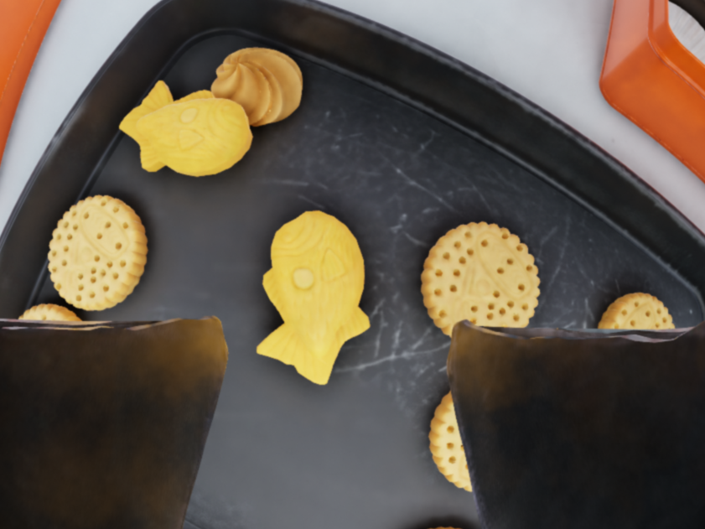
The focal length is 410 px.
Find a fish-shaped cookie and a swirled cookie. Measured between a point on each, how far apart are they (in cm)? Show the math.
Fish-shaped cookie: at (329, 289), depth ≈ 13.9 cm
Swirled cookie: at (256, 84), depth ≈ 15.5 cm
Difference across the image ≈ 9.1 cm
Depth difference = 15.5 − 13.9 = 1.6 cm
Total distance = √(difference across the image² + depth difference²) = √(9.1² + 1.6²) = 9.2 cm
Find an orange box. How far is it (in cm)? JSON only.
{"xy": [670, 81], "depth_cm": 13.5}
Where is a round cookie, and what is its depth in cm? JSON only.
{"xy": [495, 282], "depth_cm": 15.0}
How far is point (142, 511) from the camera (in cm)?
4.9
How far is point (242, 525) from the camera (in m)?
0.149
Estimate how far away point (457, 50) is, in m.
0.175
